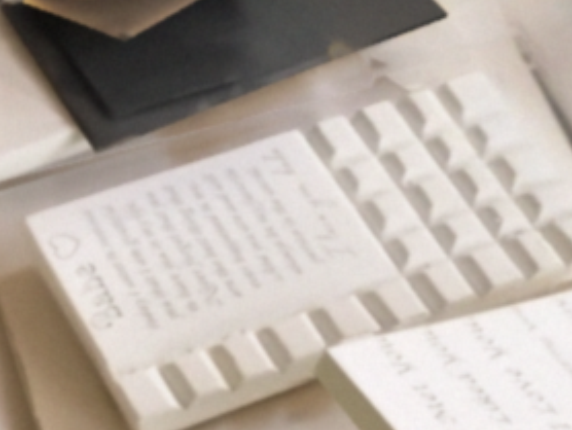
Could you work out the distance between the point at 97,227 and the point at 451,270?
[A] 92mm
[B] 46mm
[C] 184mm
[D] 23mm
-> C
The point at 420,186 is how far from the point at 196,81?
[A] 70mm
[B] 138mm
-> B
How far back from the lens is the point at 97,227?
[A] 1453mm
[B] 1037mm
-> B
